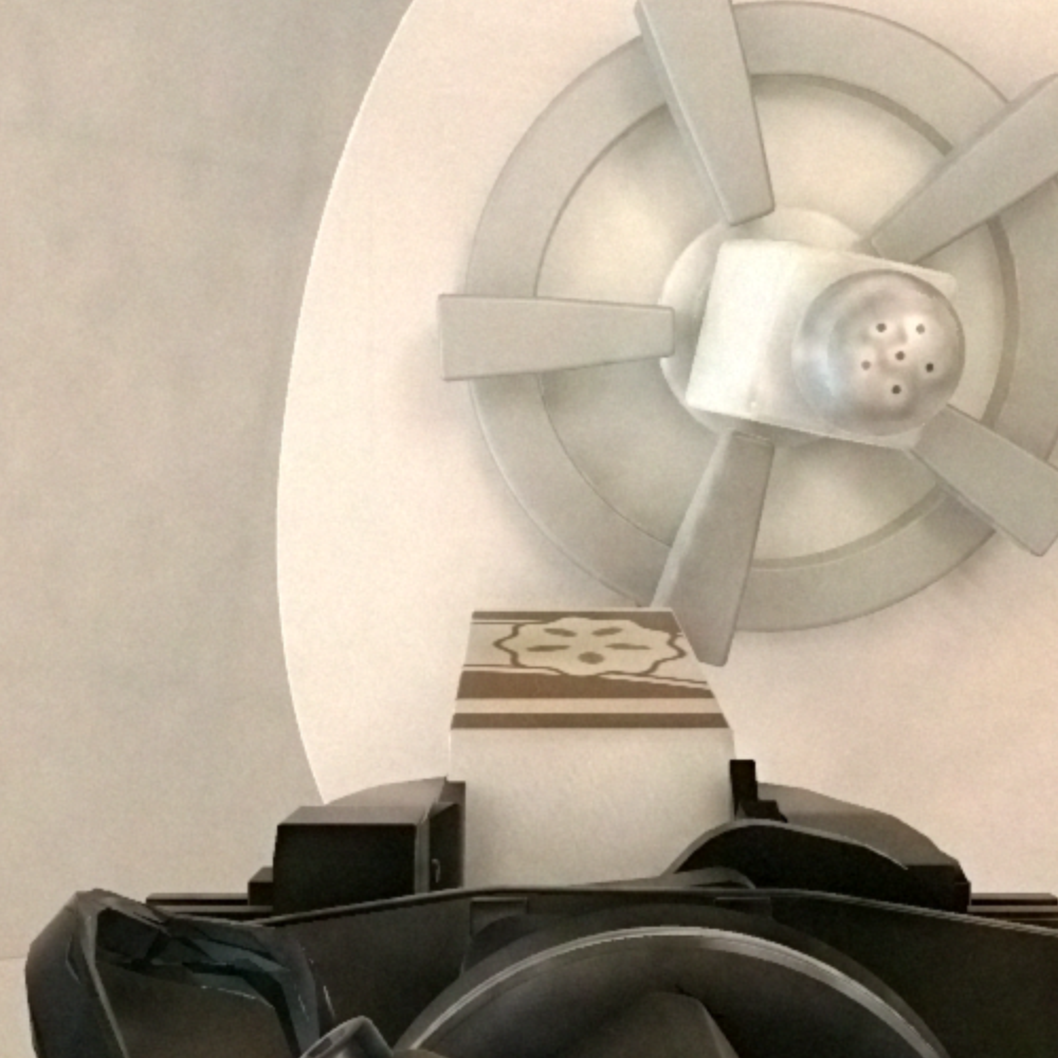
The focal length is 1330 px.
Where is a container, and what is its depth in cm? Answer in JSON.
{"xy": [762, 350], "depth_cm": 21.9}
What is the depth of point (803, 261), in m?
0.215
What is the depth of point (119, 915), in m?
0.097
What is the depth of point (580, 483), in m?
0.283
